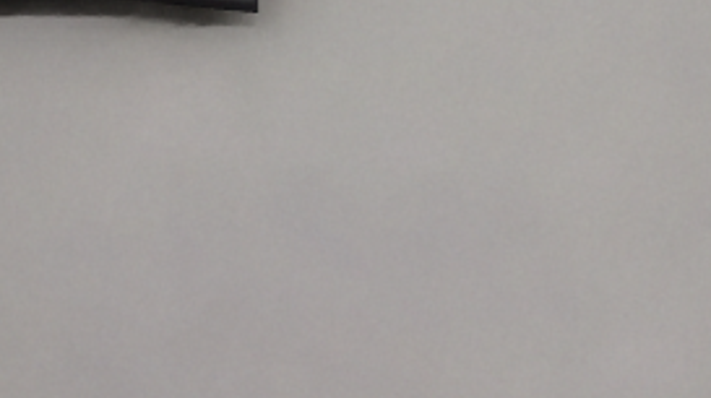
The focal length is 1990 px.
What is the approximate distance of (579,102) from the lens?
0.158 m

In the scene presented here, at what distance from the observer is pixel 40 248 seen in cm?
15.9

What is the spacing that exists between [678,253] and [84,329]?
48 mm

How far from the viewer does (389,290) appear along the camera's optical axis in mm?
159

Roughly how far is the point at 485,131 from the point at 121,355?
0.113 ft

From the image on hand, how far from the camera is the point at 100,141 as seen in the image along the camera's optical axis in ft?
0.520

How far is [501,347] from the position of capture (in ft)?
0.524

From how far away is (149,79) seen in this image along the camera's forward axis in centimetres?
15.8

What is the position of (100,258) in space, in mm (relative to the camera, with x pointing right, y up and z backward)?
(-21, -5, -159)

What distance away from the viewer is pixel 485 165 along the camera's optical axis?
0.520ft

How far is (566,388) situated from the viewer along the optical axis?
0.160 meters

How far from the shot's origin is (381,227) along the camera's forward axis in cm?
15.9

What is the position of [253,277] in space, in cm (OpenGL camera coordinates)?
(-0.8, -0.6, -15.9)

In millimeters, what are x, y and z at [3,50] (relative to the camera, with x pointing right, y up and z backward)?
(-28, 12, -158)
